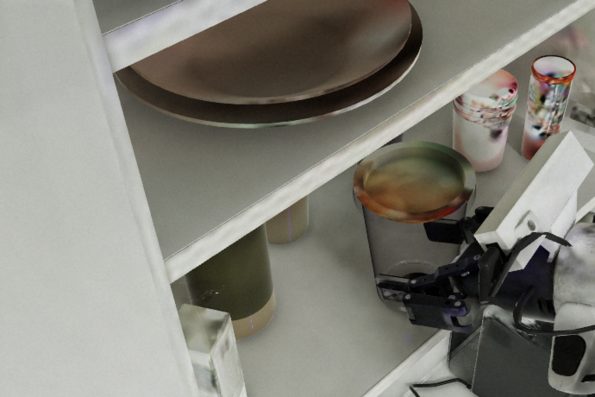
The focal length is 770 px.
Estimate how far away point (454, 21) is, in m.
0.580
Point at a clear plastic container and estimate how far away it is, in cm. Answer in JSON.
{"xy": [416, 238], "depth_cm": 62.2}
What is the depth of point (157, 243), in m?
0.381
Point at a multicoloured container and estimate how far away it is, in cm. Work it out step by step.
Position in the image: (551, 102)
Opposite edges: (527, 106), (565, 110)
Span in the image = sqrt((565 - 527)^2 + (110 - 106)^2) = 38 px
Actual span: about 4.0 cm
Distance from the camera = focal length * actual span / span in the image = 770 * 4.0 / 38 = 81.1 cm
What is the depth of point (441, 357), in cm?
148.7
